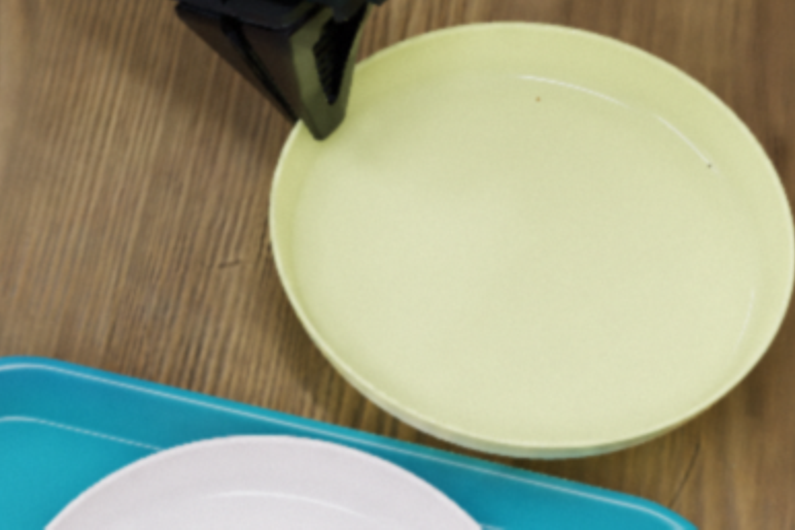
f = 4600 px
- Please report the distance between the lens and the plate located at [623, 260].
(A) 1.6 m (B) 3.1 m
- A
- Quick check: the plate located at [623, 260] wider than 0.08 m?
(A) Yes (B) No
- A
